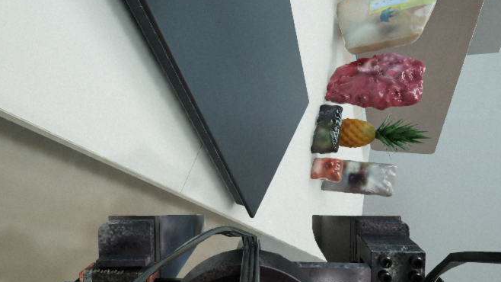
Need the vertical delta between the gripper's pointing axis and the spot at pixel 180,110 in end-effector coordinates.
A. 91 mm up
B. 91 mm down
A. 91 mm up
Report the horizontal and vertical correction that brings the gripper in line with the dark snack bag at 327,116.
A. 148 mm right / 99 mm down
B. 148 mm left / 99 mm down
C. 148 mm left / 99 mm up
D. 148 mm right / 99 mm up
D. 148 mm right / 99 mm up
Which way should the end effector shift to line up with the spot at pixel 229,200, left or right?
A. right
B. left
B. left
Measure the sideways offset of the spot at pixel 180,110 from the jaws.
A. 72 mm left
B. 72 mm right
A. 72 mm left
Please estimate the fingertips' distance from the spot at pixel 288,180.
A. 253 mm
B. 708 mm
C. 423 mm
A. 253 mm
Estimate the camera's range to the dark snack bag at 327,116.
A. 286 mm
B. 2060 mm
C. 1067 mm
D. 552 mm
D. 552 mm
